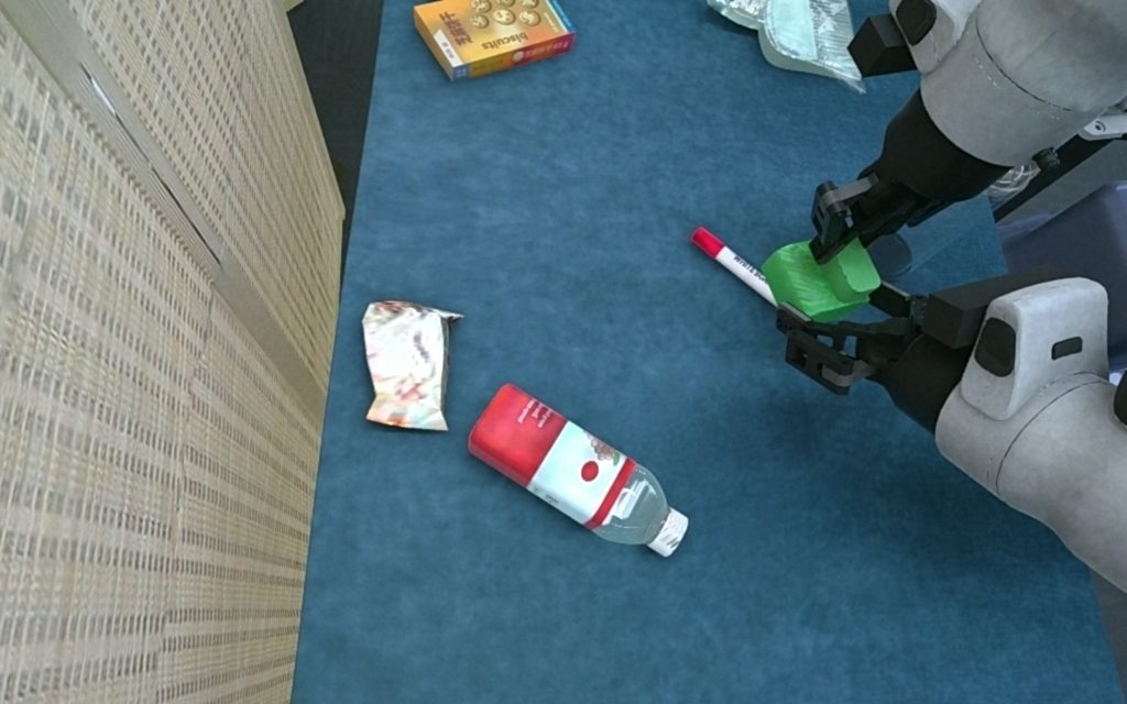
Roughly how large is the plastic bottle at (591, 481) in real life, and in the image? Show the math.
Physical size ≈ 17.1 cm
Opposite edges: (484, 412), (662, 527)
Size in the image = √((662 - 484)² + (527 - 412)²) = 212 px
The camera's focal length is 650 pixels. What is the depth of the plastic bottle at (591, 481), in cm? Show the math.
Distance = focal length · physical size / size in the image = 650 · 17.1 / 212 = 52.4 cm
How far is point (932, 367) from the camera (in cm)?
41.6
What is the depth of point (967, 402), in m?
0.382
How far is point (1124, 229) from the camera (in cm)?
78.5
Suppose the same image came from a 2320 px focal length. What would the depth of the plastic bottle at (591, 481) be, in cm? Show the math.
Distance = focal length · physical size / size in the image = 2320 · 17.1 / 212 = 187.1 cm
